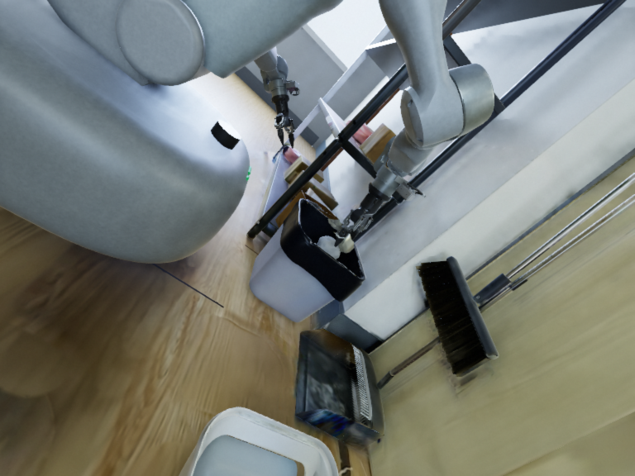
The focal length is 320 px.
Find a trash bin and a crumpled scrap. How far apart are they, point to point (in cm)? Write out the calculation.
Trash bin: pixel (293, 292), depth ≈ 85.2 cm
Crumpled scrap: pixel (328, 247), depth ≈ 89.6 cm
Difference across the image ≈ 15.3 cm
Depth difference = 89.6 − 85.2 = 4.4 cm
Total distance = √(difference across the image² + depth difference²) = √(15.3² + 4.4²) = 15.9 cm
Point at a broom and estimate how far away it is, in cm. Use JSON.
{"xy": [466, 330], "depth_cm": 66.7}
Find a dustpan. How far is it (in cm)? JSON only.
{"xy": [333, 387], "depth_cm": 83.3}
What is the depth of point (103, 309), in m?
0.54
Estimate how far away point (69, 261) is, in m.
0.56
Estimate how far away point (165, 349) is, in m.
0.57
